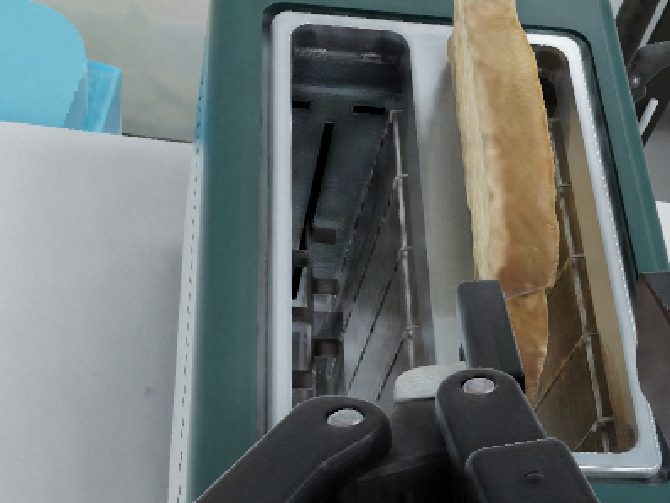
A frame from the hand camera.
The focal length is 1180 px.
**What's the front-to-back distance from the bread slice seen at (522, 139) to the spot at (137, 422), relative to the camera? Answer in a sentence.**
The additional distance from the camera to the spot at (137, 422), beyond the bread slice seen at (522, 139), is 17 centimetres.

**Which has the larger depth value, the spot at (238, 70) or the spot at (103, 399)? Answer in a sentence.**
As for the spot at (238, 70) and the spot at (103, 399), the farther away is the spot at (103, 399).

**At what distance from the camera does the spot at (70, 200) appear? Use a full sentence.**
The camera's distance to the spot at (70, 200) comes out to 49 centimetres.

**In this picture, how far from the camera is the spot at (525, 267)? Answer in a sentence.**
The z-distance from the camera to the spot at (525, 267) is 27 centimetres.

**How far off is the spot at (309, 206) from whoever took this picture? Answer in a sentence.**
The camera sees the spot at (309, 206) at a depth of 40 centimetres.

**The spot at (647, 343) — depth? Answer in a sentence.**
The distance from the camera to the spot at (647, 343) is 20 centimetres.

